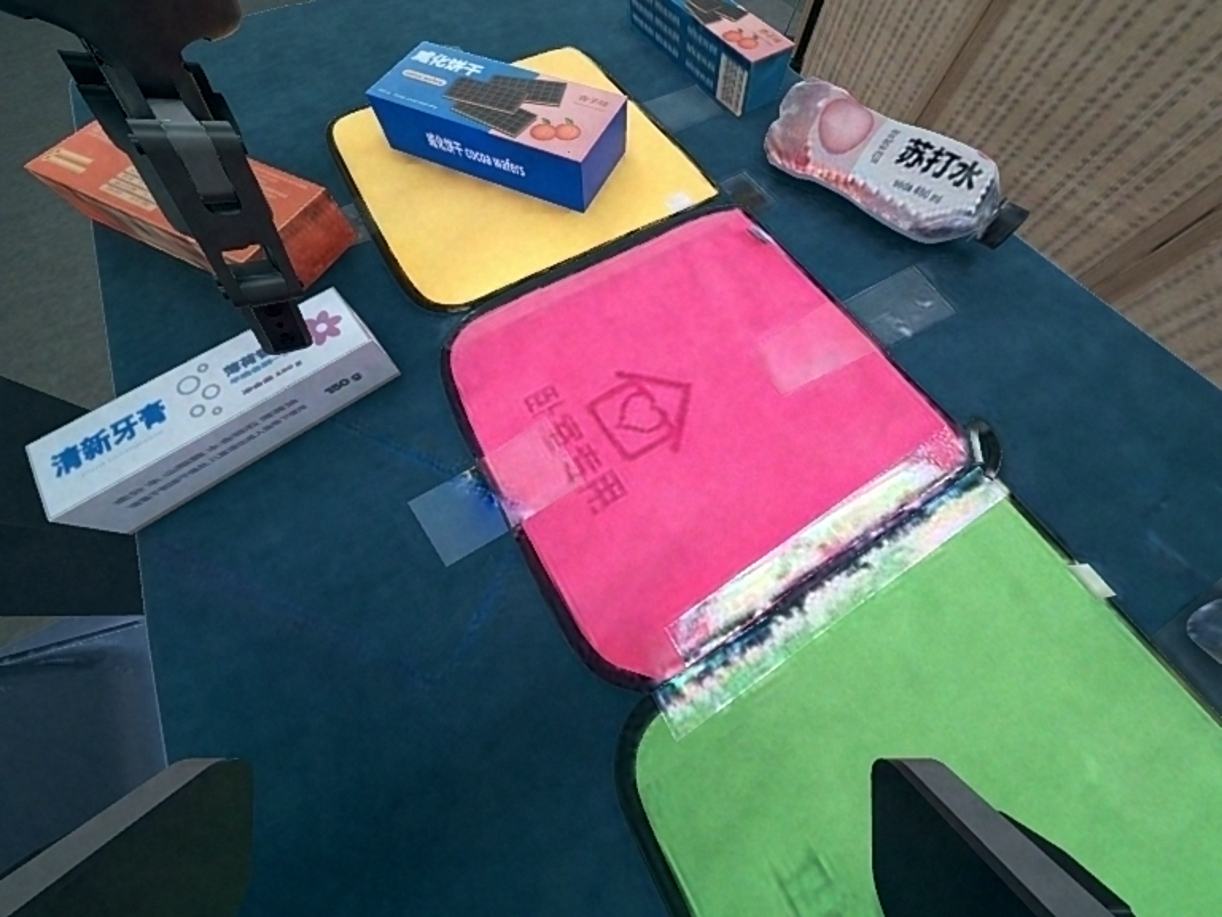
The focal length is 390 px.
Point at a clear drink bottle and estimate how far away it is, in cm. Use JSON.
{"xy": [958, 193], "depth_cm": 29.2}
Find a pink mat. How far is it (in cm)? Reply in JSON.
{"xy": [646, 457], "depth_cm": 26.6}
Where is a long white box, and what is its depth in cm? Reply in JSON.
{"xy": [88, 483], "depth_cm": 21.9}
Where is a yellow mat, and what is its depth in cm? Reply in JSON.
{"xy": [474, 239], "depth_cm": 33.9}
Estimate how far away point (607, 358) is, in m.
0.295
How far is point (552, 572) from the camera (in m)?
0.238
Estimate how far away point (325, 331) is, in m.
0.256
